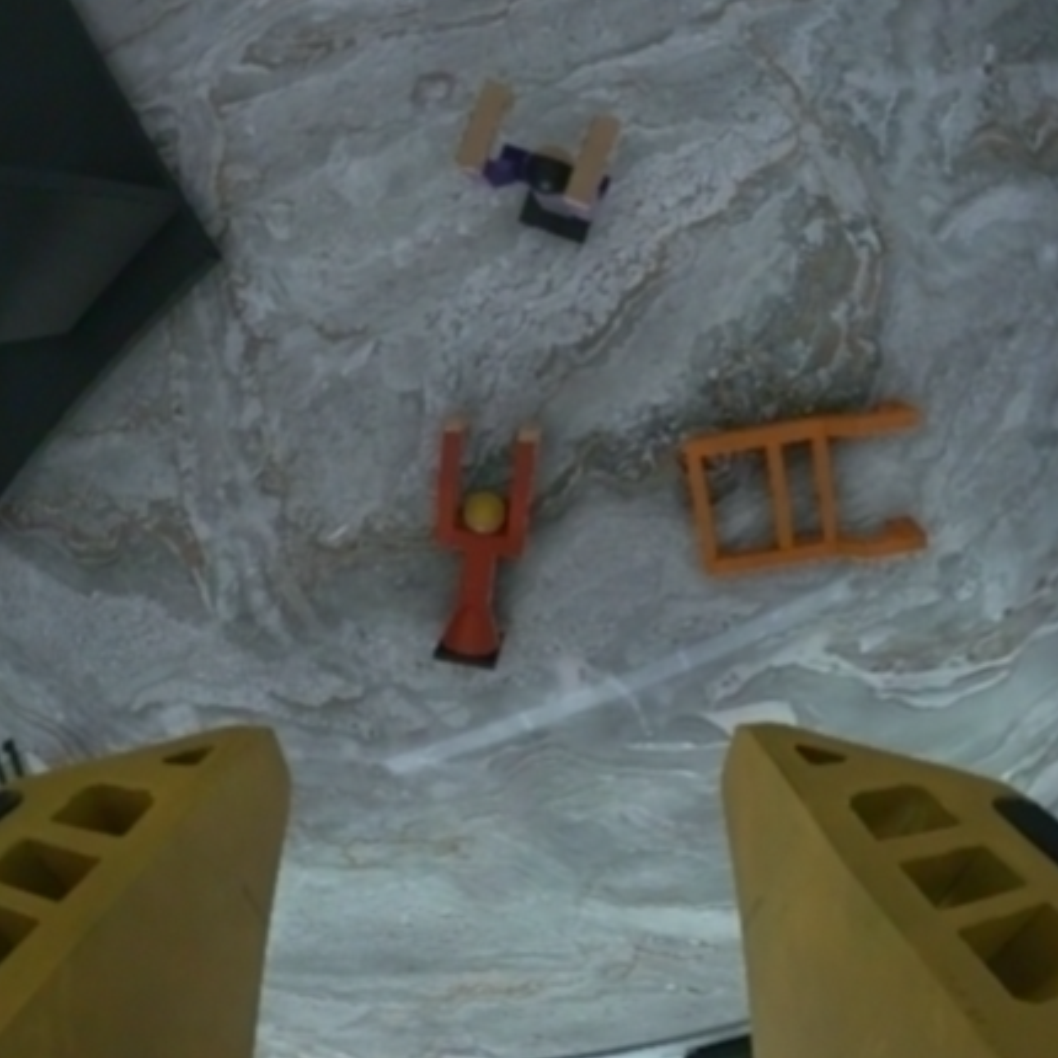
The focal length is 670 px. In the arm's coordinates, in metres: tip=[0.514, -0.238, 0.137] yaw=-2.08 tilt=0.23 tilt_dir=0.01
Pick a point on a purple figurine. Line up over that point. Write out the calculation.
Purple figurine: pixel (574, 188)
Going straight down, the gripper lands at: (562, 494)
Gap right in the picture ~ 0.005 m
Gap up in the picture ~ 0.079 m
Picture right, in the arm's axes = (cos(yaw), sin(yaw)) = (cos(-2.08), sin(-2.08)) = (-0.487, -0.873)
Picture up, in the arm's axes = (-sin(yaw), cos(yaw)) = (0.873, -0.487)
Move = gap right * picture right + gap up * picture up = 0.005 * (-0.487, -0.873) + 0.079 * (0.873, -0.487) = (0.067, -0.043) m
New position = tip + move = (0.514, -0.238) + (0.067, -0.043) = (0.581, -0.281) m
Distance to move = sqrt(0.067**2 + (-0.043)**2) = 0.080 m
Lined up to begin with (within 0.02 m)? 0.080 >= 0.02, so no
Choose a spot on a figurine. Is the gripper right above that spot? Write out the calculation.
Figurine: pixel (473, 611)
Going straight down, the gripper lands at: (562, 494)
Gap right in the picture ~ -0.026 m
Gap up in the picture ~ -0.034 m
Picture right, in the arm's axes = (cos(yaw), sin(yaw)) = (cos(-2.08), sin(-2.08)) = (-0.487, -0.873)
Picture up, in the arm's axes = (-sin(yaw), cos(yaw)) = (0.873, -0.487)
Move = gap right * picture right + gap up * picture up = -0.026 * (-0.487, -0.873) + (-0.034) * (0.873, -0.487) = (-0.017, 0.039) m
New position = tip + move = (0.514, -0.238) + (-0.017, 0.039) = (0.497, -0.199) m
Distance to move = sqrt((-0.017)**2 + 0.039**2) = 0.043 m
Lined up (within 0.02 m)? 0.043 >= 0.02, so no
